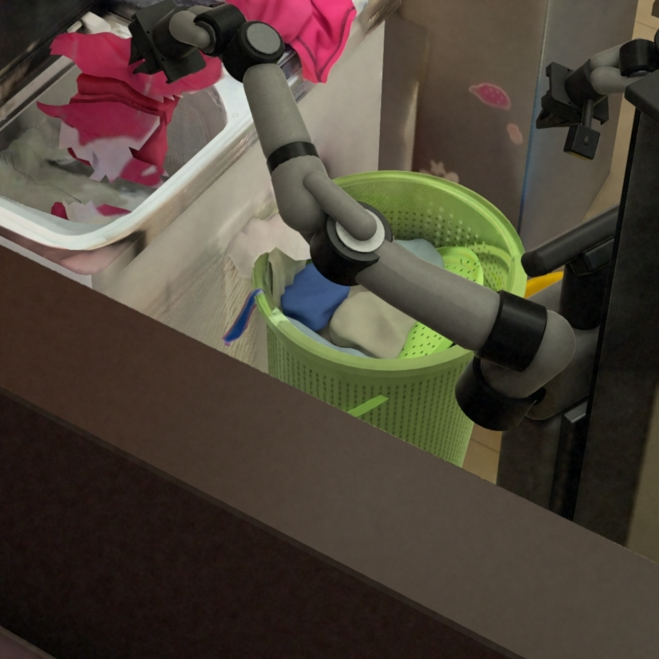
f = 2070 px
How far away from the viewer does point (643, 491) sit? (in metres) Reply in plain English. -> It's roughly 2.64 m from the lens.
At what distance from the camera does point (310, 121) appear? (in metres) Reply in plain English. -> Somewhere near 3.06 m.
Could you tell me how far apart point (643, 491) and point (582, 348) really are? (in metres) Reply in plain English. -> Around 0.20 m.
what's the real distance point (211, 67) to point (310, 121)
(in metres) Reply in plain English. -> Roughly 0.25 m.
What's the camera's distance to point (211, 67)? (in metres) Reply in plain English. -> Around 2.85 m.
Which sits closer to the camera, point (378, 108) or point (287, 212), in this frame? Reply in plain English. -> point (287, 212)
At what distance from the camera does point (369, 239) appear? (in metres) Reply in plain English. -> It's roughly 2.48 m from the lens.
